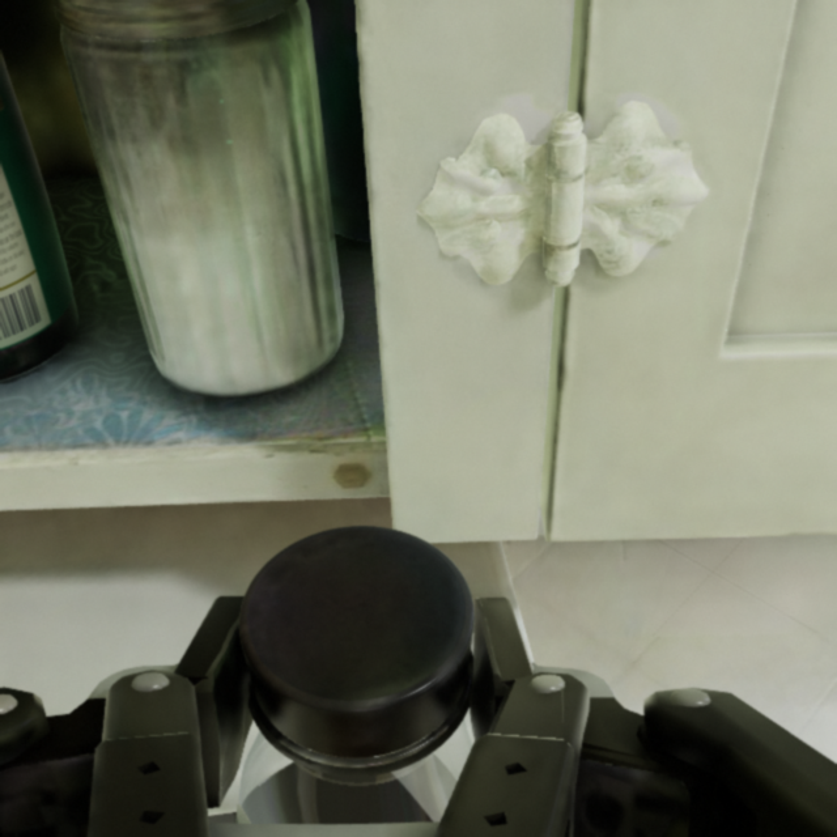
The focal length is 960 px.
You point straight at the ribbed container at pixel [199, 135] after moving 5 cm left and 10 cm up.
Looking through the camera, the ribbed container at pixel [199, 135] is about 26 cm away.
